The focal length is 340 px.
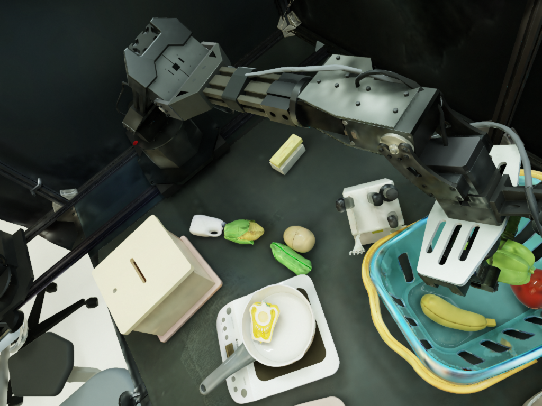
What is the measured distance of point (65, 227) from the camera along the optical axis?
0.976 m

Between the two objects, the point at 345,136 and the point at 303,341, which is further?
the point at 303,341

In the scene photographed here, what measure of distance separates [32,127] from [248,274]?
0.565 metres

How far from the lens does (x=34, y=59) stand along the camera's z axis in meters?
0.700

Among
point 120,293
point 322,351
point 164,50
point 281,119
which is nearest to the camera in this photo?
point 281,119

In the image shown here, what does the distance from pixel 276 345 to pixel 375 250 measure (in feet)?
0.710

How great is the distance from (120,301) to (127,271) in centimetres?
5.0

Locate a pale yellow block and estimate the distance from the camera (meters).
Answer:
(294,141), 0.699 meters

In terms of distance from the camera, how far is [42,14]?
2.321 feet

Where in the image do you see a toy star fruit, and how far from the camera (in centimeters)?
[516, 267], 34.8 centimeters

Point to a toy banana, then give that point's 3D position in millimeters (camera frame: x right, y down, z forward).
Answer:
[451,312], at (246, 149, 470)

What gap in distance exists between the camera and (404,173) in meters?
0.277

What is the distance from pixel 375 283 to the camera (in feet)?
1.403

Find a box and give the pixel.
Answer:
(170, 275)

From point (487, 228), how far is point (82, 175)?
891 mm

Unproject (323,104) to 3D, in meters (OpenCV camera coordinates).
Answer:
(0.043, -0.082, 0.286)

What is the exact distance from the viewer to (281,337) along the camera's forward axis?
528 millimetres

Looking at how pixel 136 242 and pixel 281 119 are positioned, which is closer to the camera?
pixel 281 119

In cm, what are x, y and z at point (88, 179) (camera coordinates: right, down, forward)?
(-47.5, -6.1, 89.5)

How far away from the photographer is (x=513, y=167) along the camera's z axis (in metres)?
0.311

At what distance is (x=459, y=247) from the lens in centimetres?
30.1
